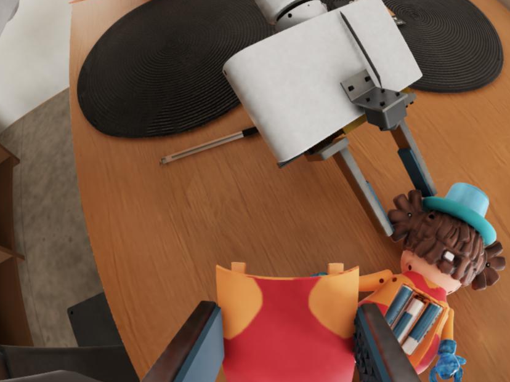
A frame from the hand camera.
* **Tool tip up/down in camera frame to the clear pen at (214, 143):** up
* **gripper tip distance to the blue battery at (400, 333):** 16.6 cm
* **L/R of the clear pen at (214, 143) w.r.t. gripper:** left
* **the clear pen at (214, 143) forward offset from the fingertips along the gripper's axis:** 28.5 cm
